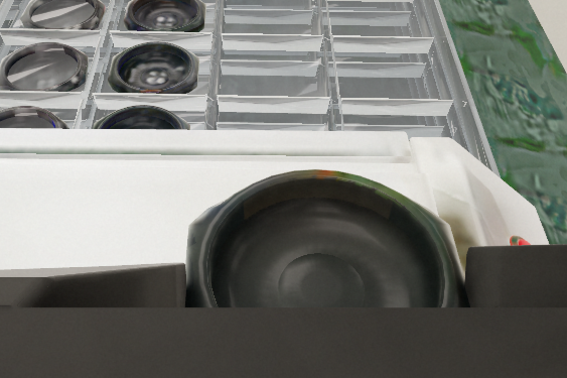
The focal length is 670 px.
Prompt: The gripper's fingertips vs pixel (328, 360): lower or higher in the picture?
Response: Higher

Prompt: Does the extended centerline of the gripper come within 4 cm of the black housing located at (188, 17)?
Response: Nope

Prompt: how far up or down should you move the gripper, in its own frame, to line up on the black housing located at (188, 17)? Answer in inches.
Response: 1.7 up

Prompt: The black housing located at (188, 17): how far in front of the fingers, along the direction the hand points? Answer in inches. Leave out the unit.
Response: 13.4

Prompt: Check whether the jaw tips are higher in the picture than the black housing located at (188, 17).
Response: Nope

